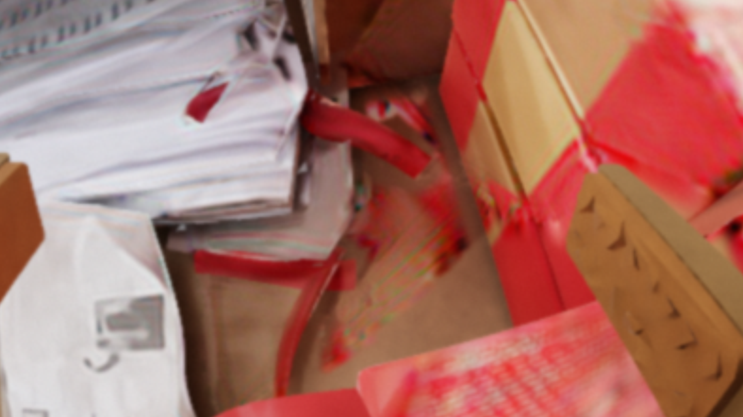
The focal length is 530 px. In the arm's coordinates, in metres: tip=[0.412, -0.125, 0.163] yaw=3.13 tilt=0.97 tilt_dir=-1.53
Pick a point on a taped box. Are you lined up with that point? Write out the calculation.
Taped box: at (700, 97)
Where the gripper would land if it went straight down: (342, 385)
Offset right in the picture ≈ 0.100 m
Offset up in the picture ≈ 0.045 m
Picture right, in the arm's axes = (cos(yaw), sin(yaw)) = (cos(3.13), sin(3.13)) = (-1.000, 0.012)
Picture up, in the arm's axes = (-sin(yaw), cos(yaw)) = (-0.012, -1.000)
Move = offset right · picture right + offset up · picture up = 0.100 · (-1.000, 0.012) + 0.045 · (-0.012, -1.000) = (-0.101, -0.044) m
New position = tip + move = (0.412, -0.125) + (-0.101, -0.044) = (0.311, -0.169) m
Length of the move = √((-0.101)² + (-0.044)²) = 0.110 m
Lined up (within 0.02 m)? 0.110 ≥ 0.02, so no
